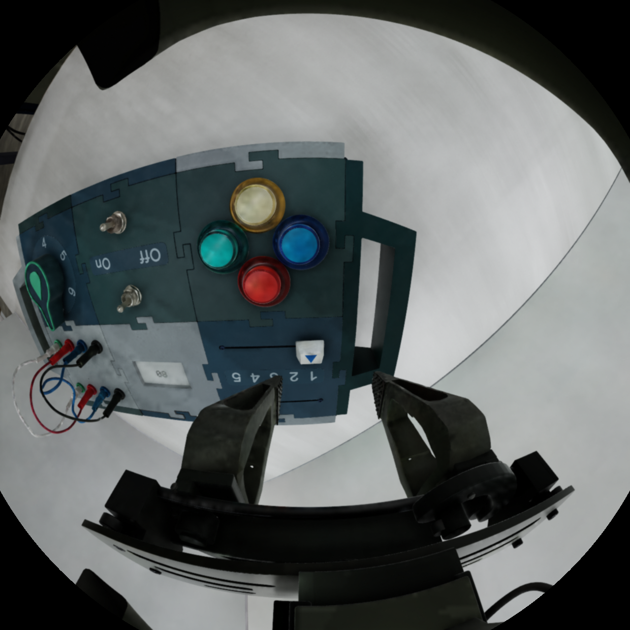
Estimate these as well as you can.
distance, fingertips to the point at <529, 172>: 34.9 cm.
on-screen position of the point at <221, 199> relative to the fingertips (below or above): Above.
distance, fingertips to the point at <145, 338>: 14.4 cm.
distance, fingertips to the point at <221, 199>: 12.5 cm.
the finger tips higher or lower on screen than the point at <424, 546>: Higher.
